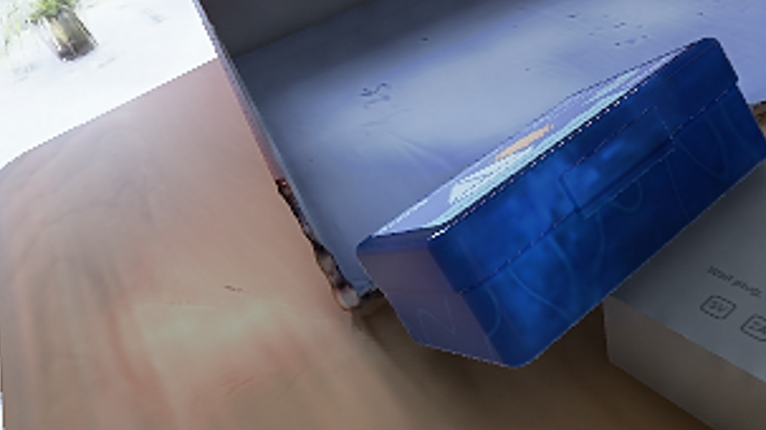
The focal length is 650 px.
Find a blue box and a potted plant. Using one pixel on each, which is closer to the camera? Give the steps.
Blue box: at (471, 244), depth ≈ 11.7 cm
Potted plant: at (66, 34), depth ≈ 171.9 cm
Depths: 11.7 < 171.9
Answer: blue box
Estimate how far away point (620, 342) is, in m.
0.14
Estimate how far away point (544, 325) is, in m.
0.12
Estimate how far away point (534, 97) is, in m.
0.24
